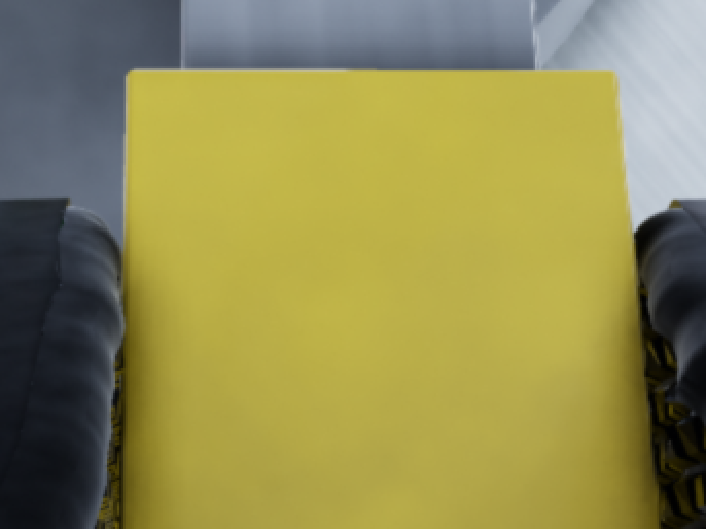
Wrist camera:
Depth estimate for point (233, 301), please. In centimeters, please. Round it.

8 centimeters

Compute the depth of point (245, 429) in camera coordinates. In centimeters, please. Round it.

8 centimeters

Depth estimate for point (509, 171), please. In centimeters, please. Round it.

8 centimeters

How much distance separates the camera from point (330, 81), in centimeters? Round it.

8 centimeters

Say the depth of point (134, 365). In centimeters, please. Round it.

8 centimeters

